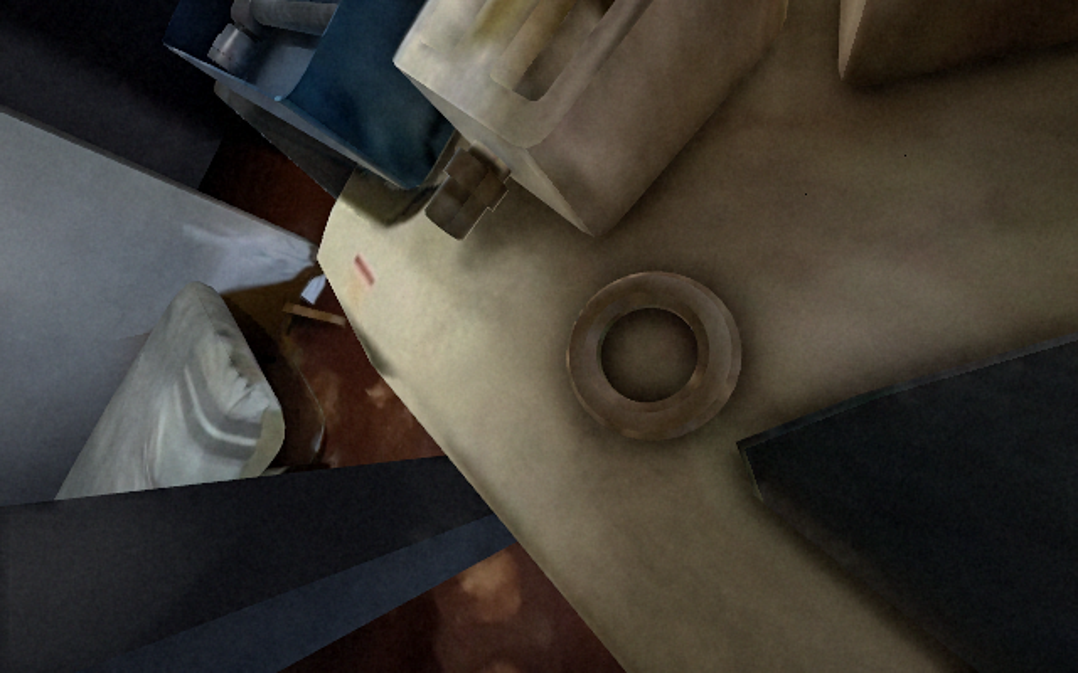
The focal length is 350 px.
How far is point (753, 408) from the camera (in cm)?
6.7
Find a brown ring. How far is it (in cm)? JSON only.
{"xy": [640, 416], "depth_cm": 7.0}
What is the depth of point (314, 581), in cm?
33.1
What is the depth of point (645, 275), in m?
0.076
